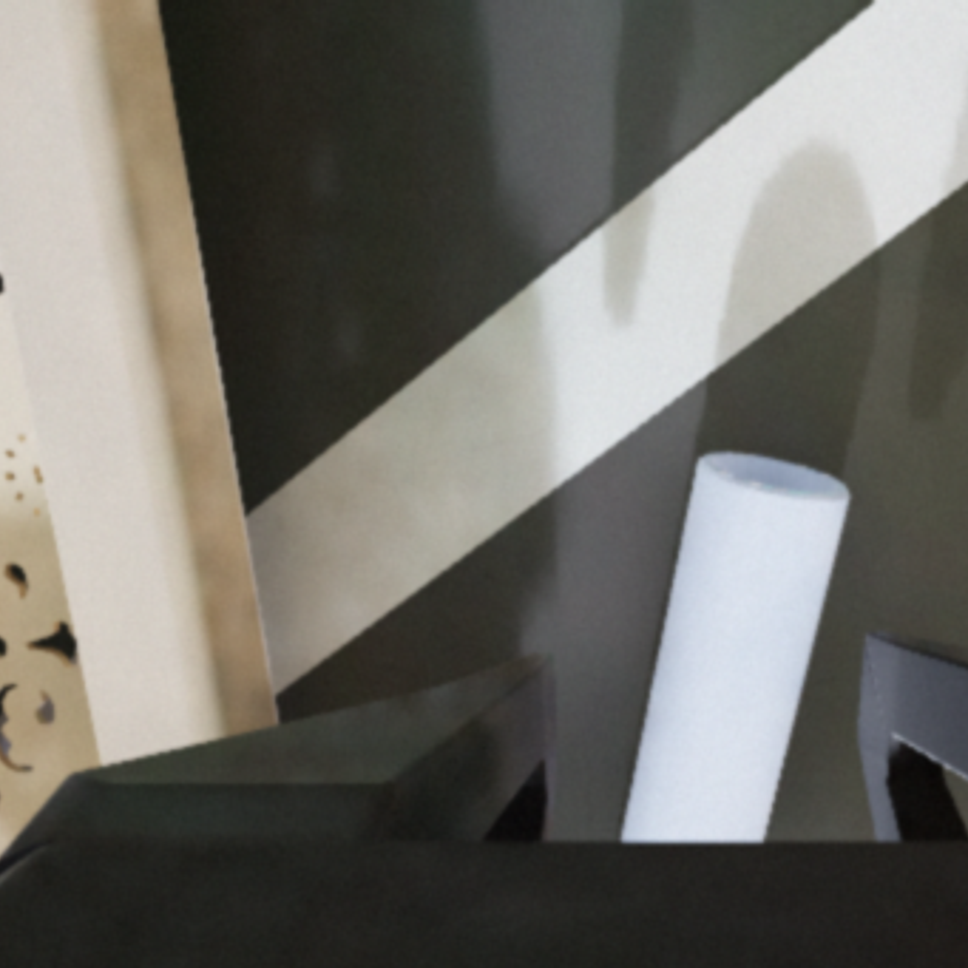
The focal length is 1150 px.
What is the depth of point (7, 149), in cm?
10.4
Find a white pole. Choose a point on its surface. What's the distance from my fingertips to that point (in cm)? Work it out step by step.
Where the fingertips would meet: pixel (708, 695), depth: about 13.6 cm
White pole: pixel (770, 549), depth: about 13.2 cm
Ahead = object depth - fingertip depth = 13.2 - 13.6 = -0.4 cm
Right of the fingertips: about 0.7 cm
Down from the fingertips: about -1.7 cm
Straight-line distance = sqrt(ahead^2 + right^2 + down^2) = sqrt((-0.4)^2 + 0.7^2 + (-1.7)^2) = 1.9 cm
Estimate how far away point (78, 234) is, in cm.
10.4
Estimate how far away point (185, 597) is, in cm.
11.1
